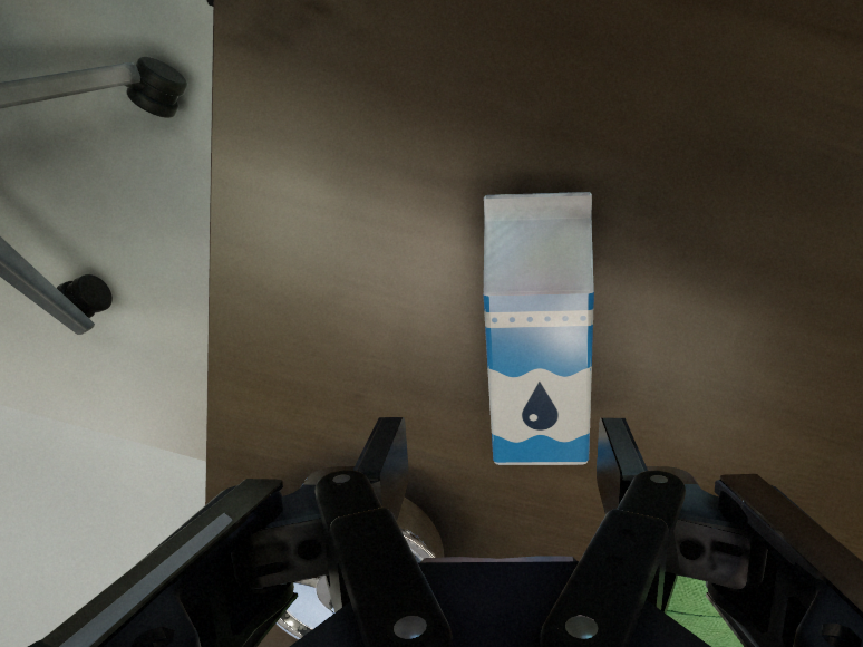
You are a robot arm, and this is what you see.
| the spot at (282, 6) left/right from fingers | Left: 7.5 cm. |
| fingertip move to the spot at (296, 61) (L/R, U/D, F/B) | Left: 7.3 cm, up: 11.5 cm, forward: 6.9 cm. |
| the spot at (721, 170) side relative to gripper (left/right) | Right. |
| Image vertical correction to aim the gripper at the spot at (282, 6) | Up. |
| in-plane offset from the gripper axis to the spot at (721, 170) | Right: 8.1 cm, up: 7.9 cm. |
